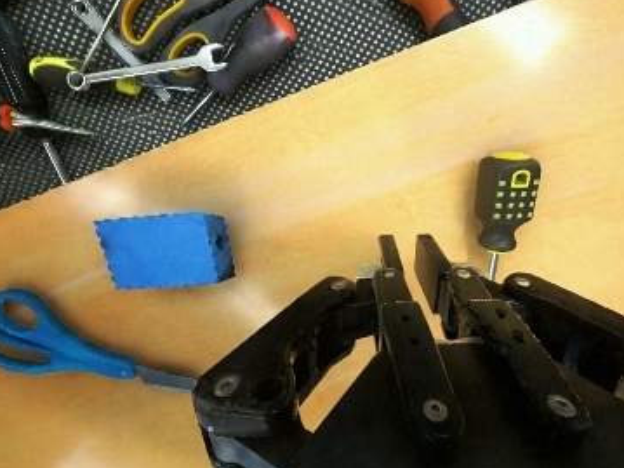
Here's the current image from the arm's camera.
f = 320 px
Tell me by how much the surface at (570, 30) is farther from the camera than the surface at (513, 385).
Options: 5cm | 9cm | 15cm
9cm
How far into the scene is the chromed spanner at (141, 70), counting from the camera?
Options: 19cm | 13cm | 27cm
27cm
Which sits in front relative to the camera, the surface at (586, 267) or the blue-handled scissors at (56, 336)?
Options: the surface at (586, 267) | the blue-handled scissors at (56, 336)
the surface at (586, 267)
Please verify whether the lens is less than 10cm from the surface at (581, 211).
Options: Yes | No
No
